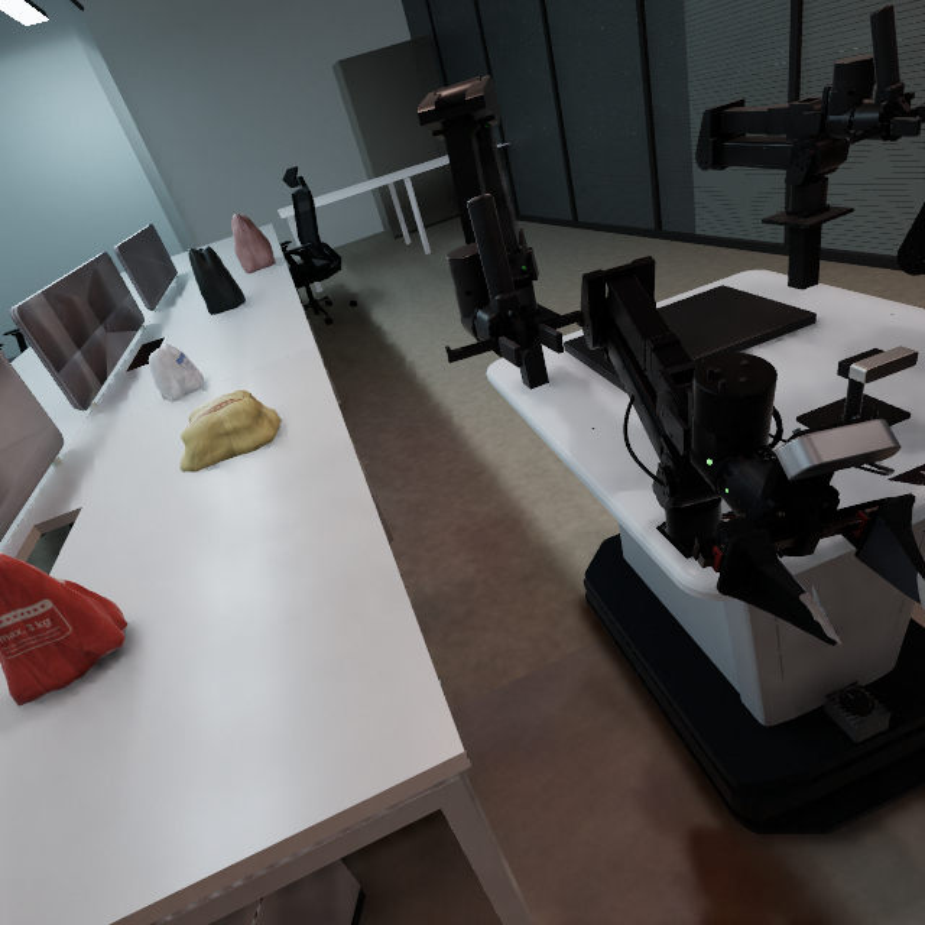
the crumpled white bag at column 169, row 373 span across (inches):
4.8
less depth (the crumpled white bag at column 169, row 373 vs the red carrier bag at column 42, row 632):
red carrier bag
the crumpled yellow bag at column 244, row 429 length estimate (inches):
8.0
